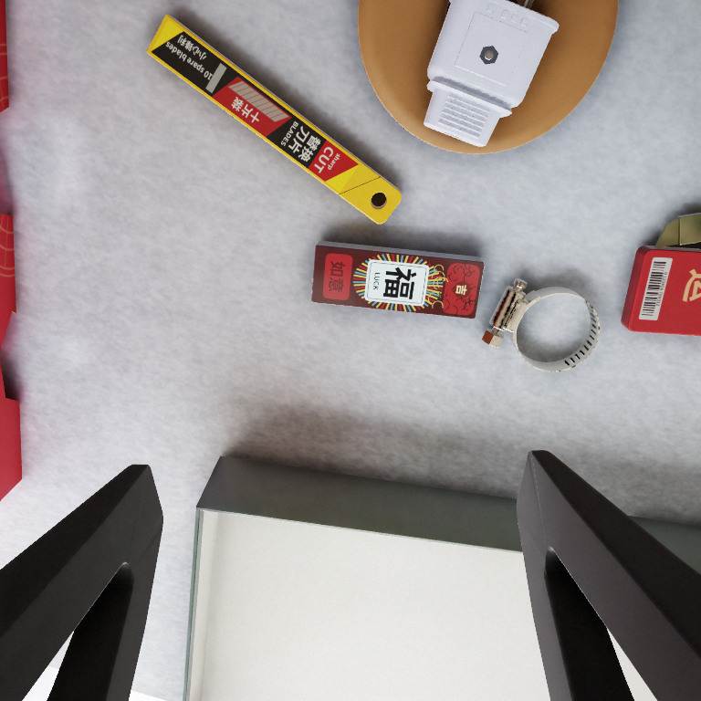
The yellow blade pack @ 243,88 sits 21.6cm from the camera.
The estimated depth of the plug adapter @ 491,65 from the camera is 18.0cm.
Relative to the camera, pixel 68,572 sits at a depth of 6.9cm.
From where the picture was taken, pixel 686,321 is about 23.8cm away.
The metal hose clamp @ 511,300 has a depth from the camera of 23.7cm.
